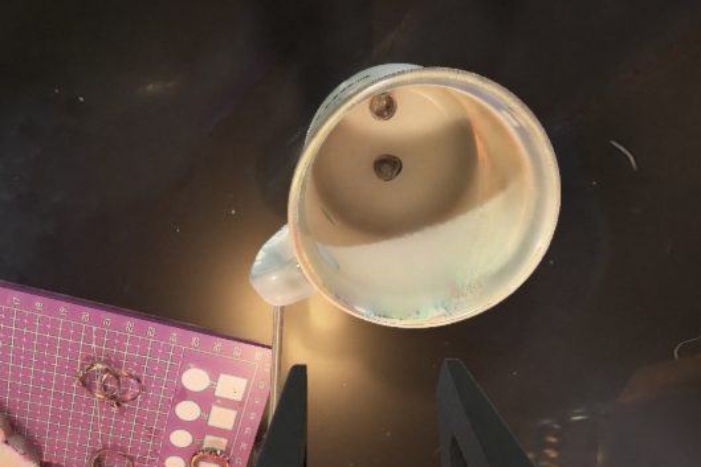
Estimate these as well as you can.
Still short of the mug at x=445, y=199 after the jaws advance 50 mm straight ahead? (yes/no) Yes.
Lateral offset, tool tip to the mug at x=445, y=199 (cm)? Right: 4.1 cm.
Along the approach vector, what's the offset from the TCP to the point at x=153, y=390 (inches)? 2.9 in.
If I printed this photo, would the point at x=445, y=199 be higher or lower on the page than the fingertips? Higher.
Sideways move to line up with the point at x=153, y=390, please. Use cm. Left: 9.2 cm.
